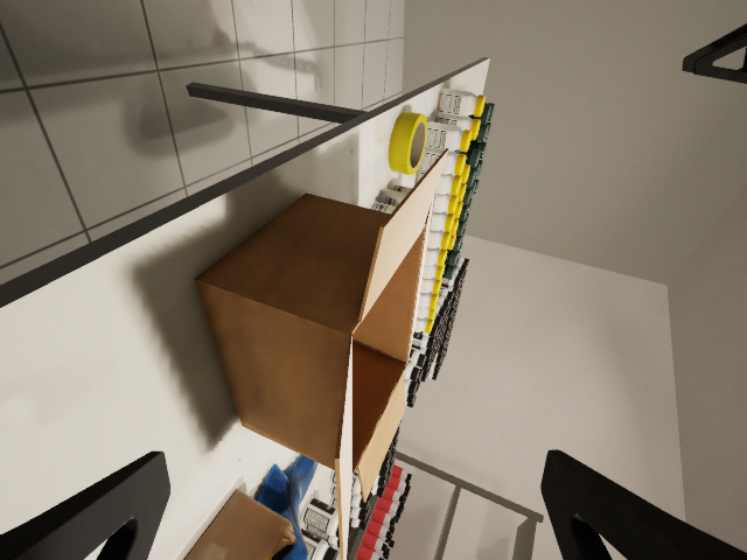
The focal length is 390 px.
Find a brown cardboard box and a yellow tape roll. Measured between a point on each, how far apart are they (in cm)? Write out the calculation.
Brown cardboard box: at (292, 385), depth ≈ 37.7 cm
Yellow tape roll: at (402, 149), depth ≈ 67.7 cm
Gap in the image plane ≈ 35.0 cm
Depth gap = 67.7 - 37.7 = 30.0 cm
Straight-line distance = √(gap in the image plane² + depth gap²) = √(35.0² + 30.0²) = 46.1 cm
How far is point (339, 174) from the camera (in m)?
0.54
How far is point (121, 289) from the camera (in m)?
0.28
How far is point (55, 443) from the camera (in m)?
0.27
